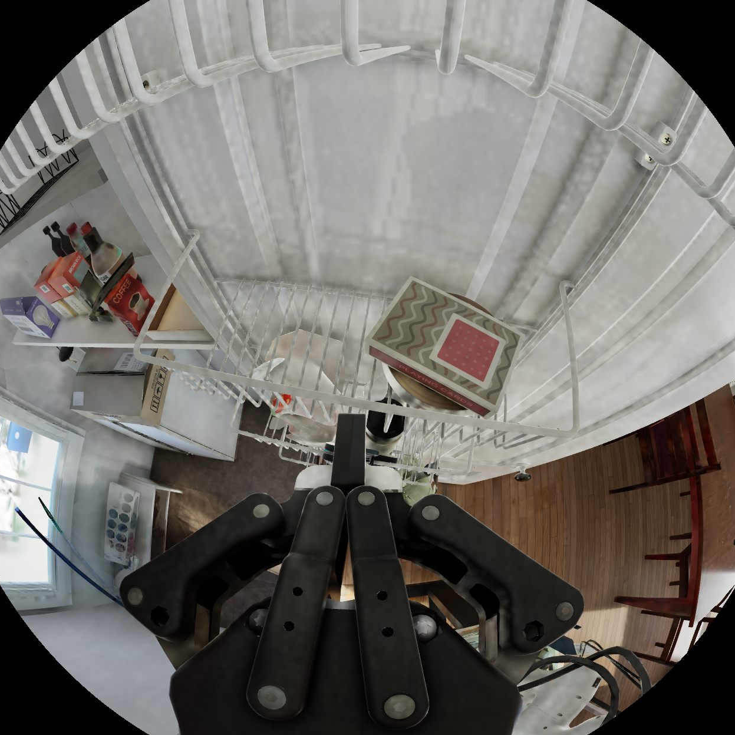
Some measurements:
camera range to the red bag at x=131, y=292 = 46.1 centimetres.
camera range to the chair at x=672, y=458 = 95.0 centimetres.
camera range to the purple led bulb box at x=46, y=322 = 50.0 centimetres.
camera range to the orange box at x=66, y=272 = 43.7 centimetres.
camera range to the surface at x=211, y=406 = 131.1 centimetres.
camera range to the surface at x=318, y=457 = 159.3 centimetres.
